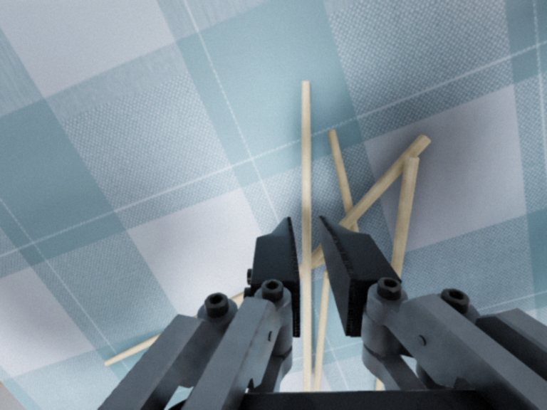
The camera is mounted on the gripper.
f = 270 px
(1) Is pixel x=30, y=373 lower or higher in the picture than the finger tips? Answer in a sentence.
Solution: Pixel x=30, y=373 is lower in the picture.
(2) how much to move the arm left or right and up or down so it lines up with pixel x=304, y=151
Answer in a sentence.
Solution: Adjust 0.1 centimetres to the right and 3.1 centimetres up.
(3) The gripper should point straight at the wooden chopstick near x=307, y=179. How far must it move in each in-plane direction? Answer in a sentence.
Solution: Adjust 0.3 centimetres to the right and 1.6 centimetres up.
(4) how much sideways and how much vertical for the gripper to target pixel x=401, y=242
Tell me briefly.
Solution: Roughly 5.7 centimetres to the right and 1.9 centimetres down.
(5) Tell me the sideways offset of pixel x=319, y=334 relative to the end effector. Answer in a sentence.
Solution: My estimate is 1.6 centimetres to the right.
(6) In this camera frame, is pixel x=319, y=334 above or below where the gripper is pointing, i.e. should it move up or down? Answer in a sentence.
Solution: That's a move down.
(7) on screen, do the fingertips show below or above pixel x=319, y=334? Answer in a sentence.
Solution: In the image, the fingertips are above pixel x=319, y=334.
